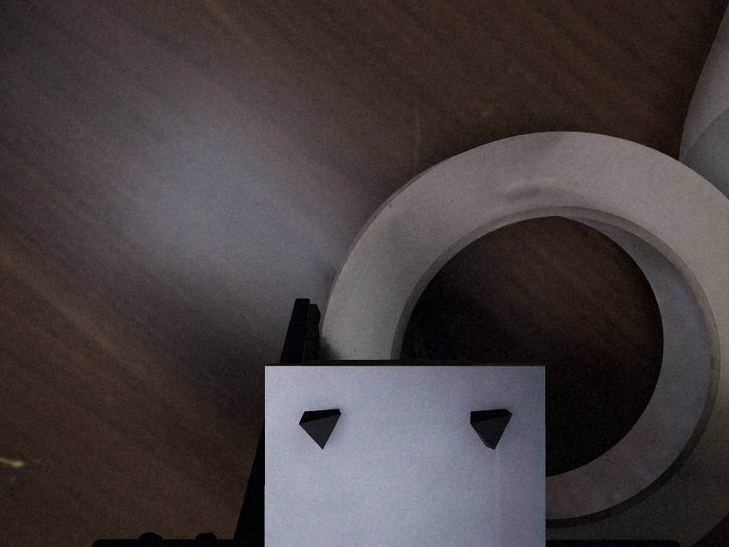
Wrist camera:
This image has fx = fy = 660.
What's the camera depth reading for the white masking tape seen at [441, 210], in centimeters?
15.8

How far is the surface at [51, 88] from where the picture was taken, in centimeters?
20.6

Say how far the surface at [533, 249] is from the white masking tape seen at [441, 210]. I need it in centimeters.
6.9

